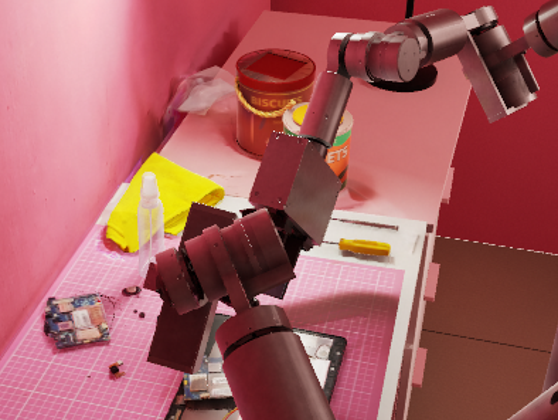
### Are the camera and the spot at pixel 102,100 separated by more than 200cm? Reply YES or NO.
NO

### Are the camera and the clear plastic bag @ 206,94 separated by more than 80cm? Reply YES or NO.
YES

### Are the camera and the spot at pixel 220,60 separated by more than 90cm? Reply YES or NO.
YES

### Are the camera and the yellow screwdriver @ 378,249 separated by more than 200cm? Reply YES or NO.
NO

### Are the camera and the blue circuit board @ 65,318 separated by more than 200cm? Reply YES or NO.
NO

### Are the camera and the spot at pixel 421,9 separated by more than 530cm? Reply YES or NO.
NO

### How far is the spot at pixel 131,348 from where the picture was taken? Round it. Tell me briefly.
The spot at pixel 131,348 has a depth from the camera of 120cm.

